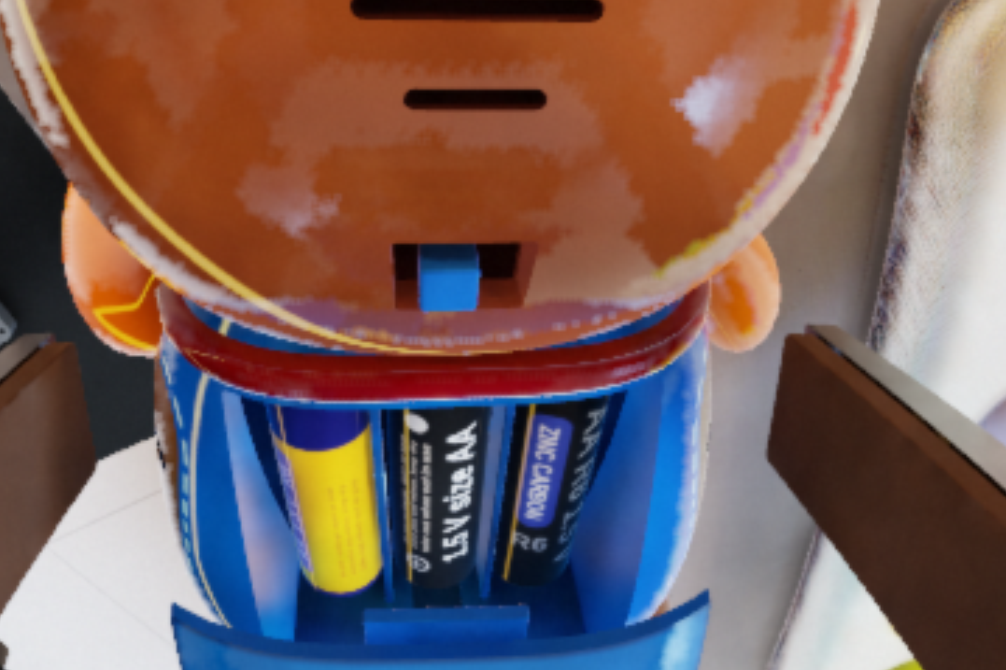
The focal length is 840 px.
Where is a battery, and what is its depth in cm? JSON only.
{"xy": [446, 520], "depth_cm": 12.0}
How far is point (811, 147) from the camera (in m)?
0.067
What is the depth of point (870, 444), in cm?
6.6
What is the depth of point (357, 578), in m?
0.133
